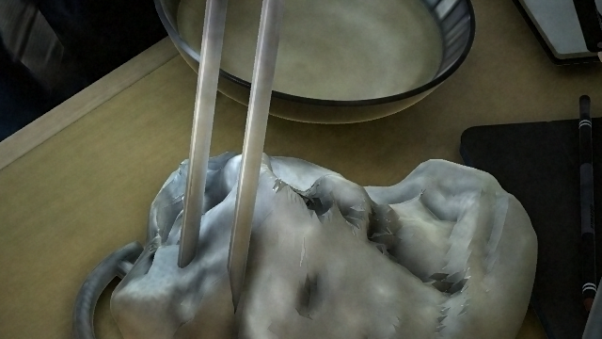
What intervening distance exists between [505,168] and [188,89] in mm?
200

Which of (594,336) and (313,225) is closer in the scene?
(594,336)

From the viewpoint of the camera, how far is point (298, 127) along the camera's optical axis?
1.068 meters

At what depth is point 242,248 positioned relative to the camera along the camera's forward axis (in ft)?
2.843

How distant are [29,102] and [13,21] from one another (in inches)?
2.13

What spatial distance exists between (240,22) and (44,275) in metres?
0.249

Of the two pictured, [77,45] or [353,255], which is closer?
[353,255]

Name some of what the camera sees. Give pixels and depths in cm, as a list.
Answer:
- black pencil [589, 235]: 100.3 cm

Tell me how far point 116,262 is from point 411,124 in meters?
0.231

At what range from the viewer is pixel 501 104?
43.83 inches

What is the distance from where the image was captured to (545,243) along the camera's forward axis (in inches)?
39.49

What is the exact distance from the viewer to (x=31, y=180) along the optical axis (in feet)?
3.284

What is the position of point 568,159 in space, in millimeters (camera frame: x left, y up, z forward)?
(-162, 6, 1063)

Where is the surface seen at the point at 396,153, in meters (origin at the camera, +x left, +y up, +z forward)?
(-0.058, 0.009, 1.063)

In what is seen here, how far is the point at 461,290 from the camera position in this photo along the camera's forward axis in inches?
35.83

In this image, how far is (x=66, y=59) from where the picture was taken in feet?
3.625

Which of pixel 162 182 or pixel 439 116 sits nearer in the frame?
pixel 162 182

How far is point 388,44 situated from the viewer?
43.99 inches
